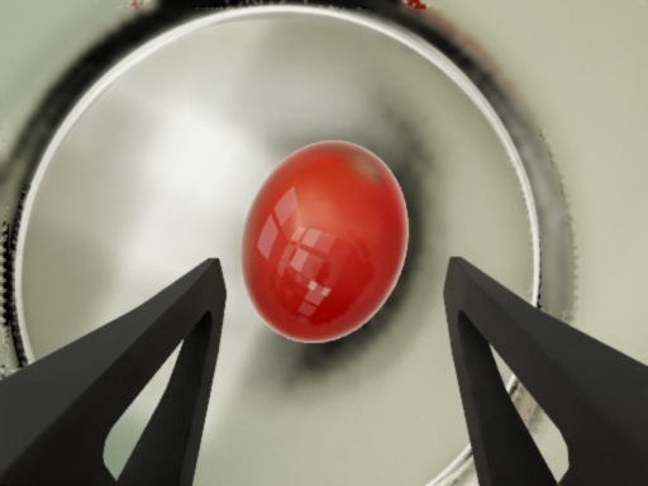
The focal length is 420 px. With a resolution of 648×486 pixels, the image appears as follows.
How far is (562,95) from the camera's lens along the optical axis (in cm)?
14.7

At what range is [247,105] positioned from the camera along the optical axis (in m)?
0.165

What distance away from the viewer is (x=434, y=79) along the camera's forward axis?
16.9 centimetres

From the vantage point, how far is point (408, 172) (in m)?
0.176

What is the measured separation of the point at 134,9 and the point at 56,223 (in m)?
0.086

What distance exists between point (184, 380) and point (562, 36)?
14.5cm

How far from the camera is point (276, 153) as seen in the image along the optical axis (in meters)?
0.169

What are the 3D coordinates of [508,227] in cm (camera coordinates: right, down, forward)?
(8.0, -0.7, 18.4)

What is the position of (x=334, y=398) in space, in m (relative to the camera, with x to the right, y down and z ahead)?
(0.005, 0.070, 0.191)

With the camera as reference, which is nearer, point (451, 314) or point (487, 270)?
point (451, 314)

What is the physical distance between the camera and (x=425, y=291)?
18.6 cm

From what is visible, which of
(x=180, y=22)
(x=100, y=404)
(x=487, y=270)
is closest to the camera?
(x=100, y=404)

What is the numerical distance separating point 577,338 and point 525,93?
12.4cm

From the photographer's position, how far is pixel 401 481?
0.203 m

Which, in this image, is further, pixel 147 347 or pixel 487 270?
pixel 487 270

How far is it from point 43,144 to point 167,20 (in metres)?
0.066

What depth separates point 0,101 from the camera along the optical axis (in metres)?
0.142

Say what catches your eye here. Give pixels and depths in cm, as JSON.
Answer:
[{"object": "red tomato", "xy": [306, 241], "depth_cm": 12.9}]
